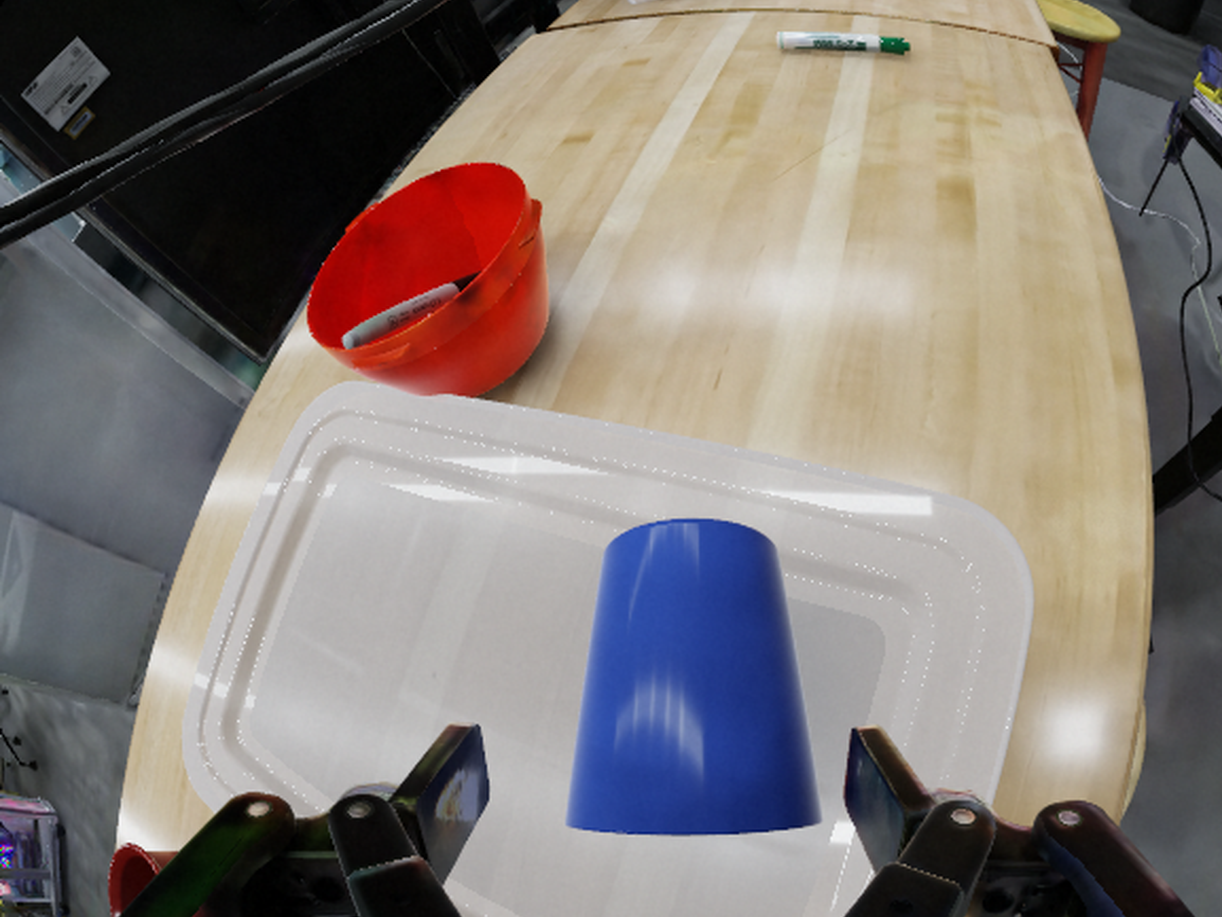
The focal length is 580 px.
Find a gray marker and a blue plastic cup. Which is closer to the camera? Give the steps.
Gray marker: pixel (380, 329), depth ≈ 24.3 cm
Blue plastic cup: pixel (697, 617), depth ≈ 16.4 cm
Comparison: 16.4 < 24.3
Answer: blue plastic cup
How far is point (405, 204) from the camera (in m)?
0.292
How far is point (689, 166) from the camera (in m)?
0.354
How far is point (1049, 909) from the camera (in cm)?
6.8
